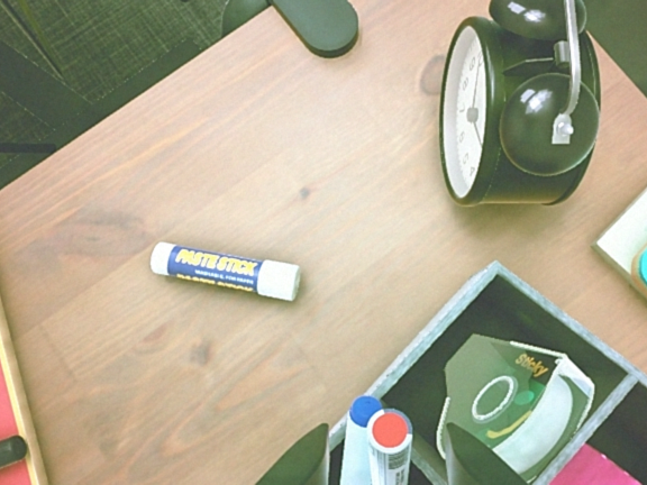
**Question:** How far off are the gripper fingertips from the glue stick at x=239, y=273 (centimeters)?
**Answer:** 15.4 cm

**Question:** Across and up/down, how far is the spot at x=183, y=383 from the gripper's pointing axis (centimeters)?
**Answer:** left: 11.4 cm / down: 2.7 cm

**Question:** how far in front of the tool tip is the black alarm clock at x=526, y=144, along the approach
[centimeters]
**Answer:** 5.2 cm

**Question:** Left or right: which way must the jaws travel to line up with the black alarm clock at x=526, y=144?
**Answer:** right

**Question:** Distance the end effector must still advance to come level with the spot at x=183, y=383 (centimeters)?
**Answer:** 12.7 cm

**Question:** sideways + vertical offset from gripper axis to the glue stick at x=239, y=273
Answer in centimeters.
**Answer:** left: 7.9 cm / up: 3.8 cm

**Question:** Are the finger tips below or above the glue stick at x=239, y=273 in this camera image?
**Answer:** below

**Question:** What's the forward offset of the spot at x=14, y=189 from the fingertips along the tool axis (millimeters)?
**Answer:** 164 mm

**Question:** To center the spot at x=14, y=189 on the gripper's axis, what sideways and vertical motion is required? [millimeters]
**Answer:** left: 227 mm / up: 85 mm

